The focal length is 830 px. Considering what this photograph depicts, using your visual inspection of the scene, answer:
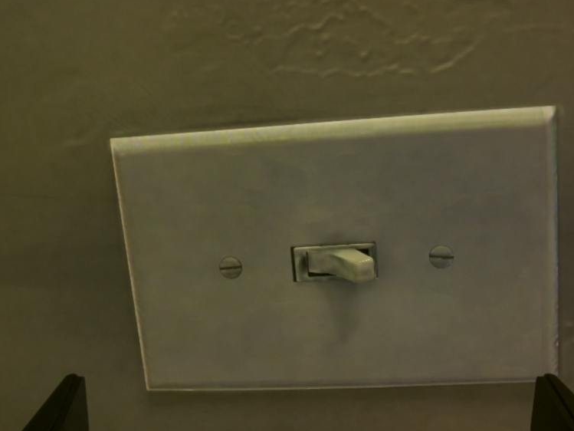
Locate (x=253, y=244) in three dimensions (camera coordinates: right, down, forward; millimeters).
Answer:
(-10, 8, 241)

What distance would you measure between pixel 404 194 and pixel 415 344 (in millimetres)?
45

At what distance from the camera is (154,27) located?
23.0 centimetres

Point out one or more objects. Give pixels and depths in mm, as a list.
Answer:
- light switch toggle (338, 264): 232 mm
- light switch plate (201, 216): 239 mm

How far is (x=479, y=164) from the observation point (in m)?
0.224

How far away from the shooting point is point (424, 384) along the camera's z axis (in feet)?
0.805

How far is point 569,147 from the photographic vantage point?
22.4 cm

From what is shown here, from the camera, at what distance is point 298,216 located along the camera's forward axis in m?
0.236

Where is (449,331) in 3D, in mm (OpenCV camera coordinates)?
(47, 33, 239)

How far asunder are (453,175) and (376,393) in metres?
0.071

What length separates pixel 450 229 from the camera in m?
0.232

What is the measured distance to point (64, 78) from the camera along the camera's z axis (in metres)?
0.237

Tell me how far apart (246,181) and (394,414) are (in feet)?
0.278

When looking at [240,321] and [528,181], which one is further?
[240,321]

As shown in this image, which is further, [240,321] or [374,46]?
[240,321]

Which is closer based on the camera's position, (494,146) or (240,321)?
(494,146)

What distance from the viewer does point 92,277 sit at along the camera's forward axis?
0.252 m

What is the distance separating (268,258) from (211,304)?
0.90 inches
